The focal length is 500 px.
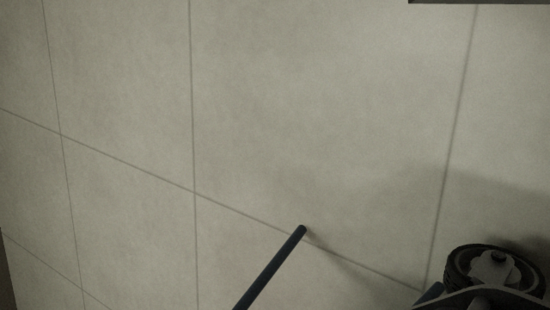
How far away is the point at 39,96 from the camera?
1600 millimetres

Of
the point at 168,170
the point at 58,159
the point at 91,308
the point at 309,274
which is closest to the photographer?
the point at 309,274

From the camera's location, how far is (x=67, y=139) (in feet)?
5.148

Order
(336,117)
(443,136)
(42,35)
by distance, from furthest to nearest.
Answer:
1. (42,35)
2. (336,117)
3. (443,136)

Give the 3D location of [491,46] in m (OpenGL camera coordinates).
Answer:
(0.317, 0.159, -0.733)

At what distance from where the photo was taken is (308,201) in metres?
1.037

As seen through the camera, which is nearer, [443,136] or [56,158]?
[443,136]

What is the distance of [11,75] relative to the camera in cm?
167.3

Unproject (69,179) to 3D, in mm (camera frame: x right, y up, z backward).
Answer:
(-672, -80, -1639)

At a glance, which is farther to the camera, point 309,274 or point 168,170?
point 168,170

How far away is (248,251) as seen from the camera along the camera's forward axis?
119.7cm

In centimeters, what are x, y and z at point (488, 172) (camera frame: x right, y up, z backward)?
(33.6, -2.8, -79.0)

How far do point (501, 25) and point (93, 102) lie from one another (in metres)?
1.094

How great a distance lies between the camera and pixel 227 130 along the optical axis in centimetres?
112.2

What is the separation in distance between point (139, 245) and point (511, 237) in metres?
1.052

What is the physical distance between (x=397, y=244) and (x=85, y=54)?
3.189 ft

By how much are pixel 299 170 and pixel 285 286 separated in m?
0.298

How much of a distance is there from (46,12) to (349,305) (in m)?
1.145

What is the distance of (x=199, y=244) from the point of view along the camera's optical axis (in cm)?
130.8

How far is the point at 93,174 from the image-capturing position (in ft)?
5.039

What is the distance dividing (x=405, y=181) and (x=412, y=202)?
41 millimetres

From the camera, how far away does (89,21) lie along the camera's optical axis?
4.322 ft
